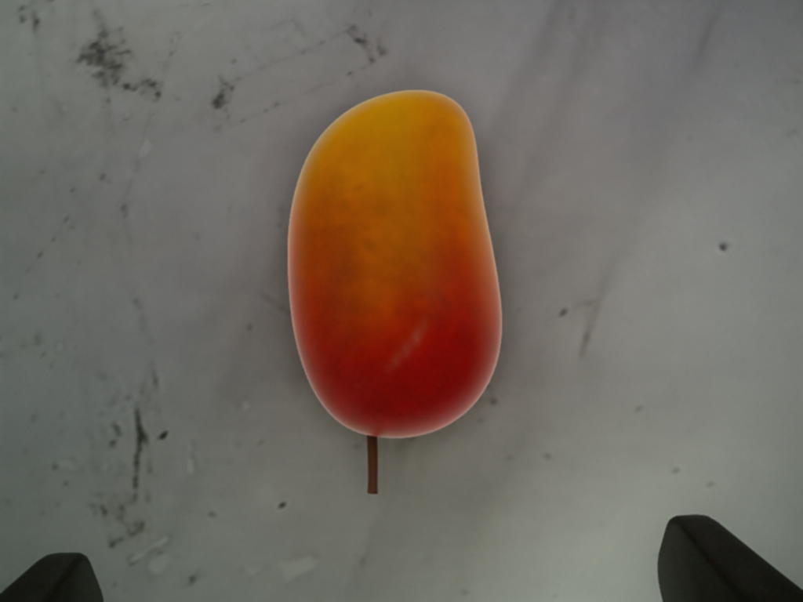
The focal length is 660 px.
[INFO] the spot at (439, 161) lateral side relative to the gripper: right
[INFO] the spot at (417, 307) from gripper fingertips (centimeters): 5.2
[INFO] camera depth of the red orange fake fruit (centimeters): 13.3
